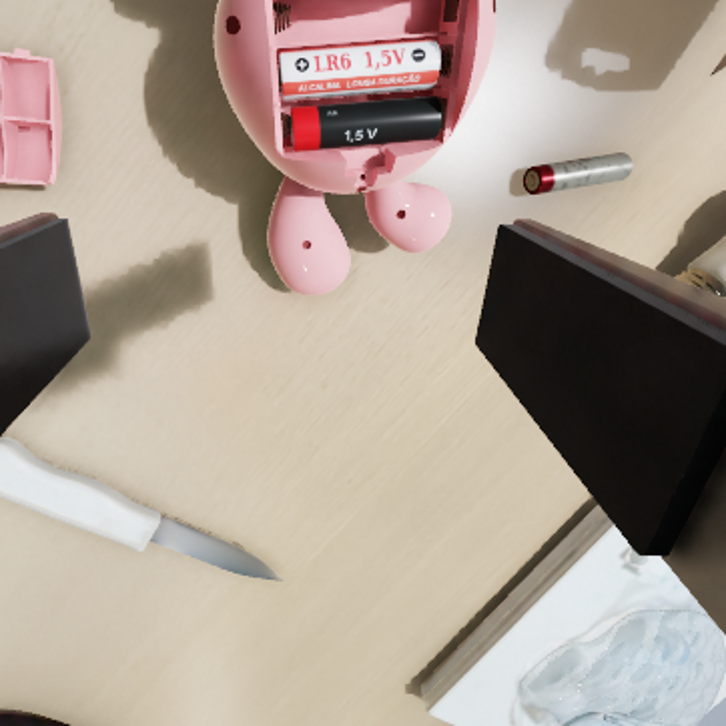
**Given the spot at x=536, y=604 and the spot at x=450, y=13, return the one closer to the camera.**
the spot at x=450, y=13

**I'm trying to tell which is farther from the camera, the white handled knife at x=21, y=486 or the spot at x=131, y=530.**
the spot at x=131, y=530

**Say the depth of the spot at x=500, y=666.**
35.5 cm

